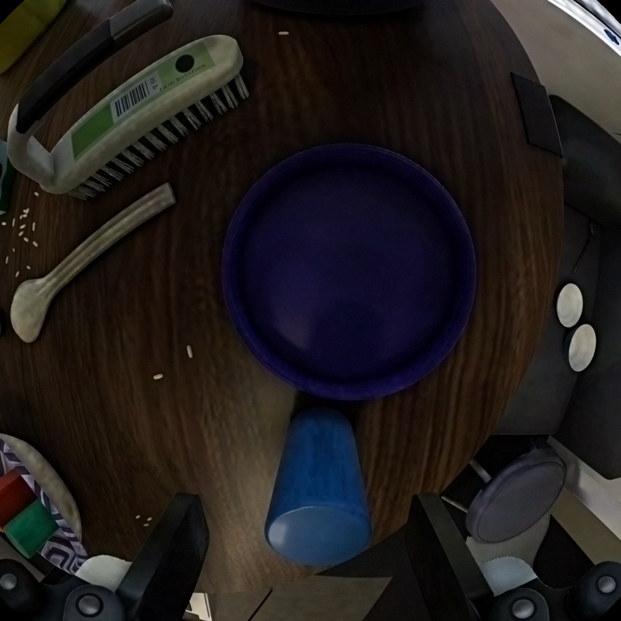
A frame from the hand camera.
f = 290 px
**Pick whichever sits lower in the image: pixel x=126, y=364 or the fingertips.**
the fingertips

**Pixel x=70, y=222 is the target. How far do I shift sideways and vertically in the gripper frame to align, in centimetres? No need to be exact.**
left 13 cm; up 10 cm

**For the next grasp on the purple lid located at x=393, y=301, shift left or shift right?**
right

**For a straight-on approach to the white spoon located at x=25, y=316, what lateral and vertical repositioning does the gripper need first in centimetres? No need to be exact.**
left 17 cm; up 5 cm

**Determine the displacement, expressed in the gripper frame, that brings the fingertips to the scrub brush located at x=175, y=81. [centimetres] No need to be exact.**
left 5 cm; up 14 cm; forward 2 cm

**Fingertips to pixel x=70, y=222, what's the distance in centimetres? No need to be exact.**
17 cm

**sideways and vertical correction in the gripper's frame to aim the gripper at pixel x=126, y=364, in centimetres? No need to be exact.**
left 9 cm; up 3 cm

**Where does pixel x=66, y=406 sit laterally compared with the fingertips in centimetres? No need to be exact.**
left 15 cm

